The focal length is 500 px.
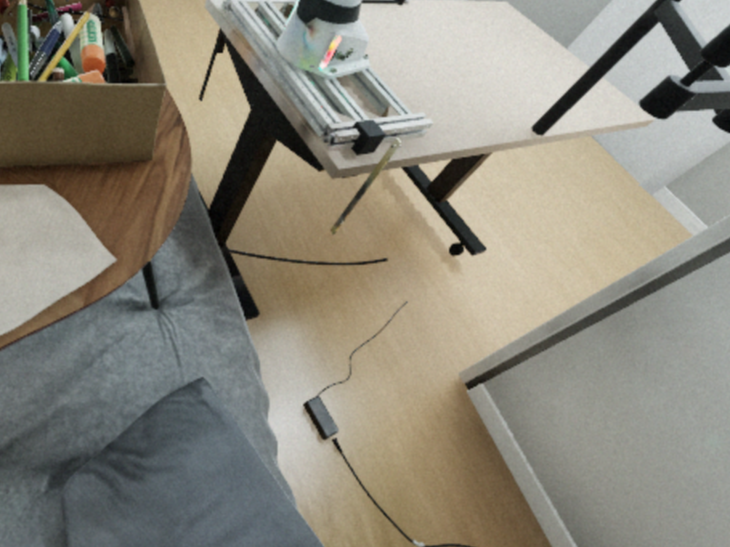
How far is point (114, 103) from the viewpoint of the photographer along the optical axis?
0.442 meters

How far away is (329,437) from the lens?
1486 mm

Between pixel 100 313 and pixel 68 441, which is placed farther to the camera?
pixel 100 313

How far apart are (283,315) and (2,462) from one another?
103.7 centimetres

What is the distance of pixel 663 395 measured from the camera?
4.860 feet

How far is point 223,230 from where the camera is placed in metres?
1.416

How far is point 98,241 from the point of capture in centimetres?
44.3

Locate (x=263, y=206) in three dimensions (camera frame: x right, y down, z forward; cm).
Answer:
(-41.0, -26.1, 189.0)

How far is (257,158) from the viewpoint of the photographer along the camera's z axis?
1.212 metres

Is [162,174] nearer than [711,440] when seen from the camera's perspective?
Yes

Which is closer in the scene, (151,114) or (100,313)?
(151,114)

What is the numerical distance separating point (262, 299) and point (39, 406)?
3.121ft

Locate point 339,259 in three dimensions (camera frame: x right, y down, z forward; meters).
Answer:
(-0.134, -0.058, 1.937)

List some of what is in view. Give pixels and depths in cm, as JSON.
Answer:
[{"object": "flat sheet", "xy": [4, 270], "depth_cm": 37.8}]

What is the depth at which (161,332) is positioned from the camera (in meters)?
0.931

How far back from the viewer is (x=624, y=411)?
5.077ft

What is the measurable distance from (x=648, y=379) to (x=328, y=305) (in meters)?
0.822

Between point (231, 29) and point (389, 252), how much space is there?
116.5cm
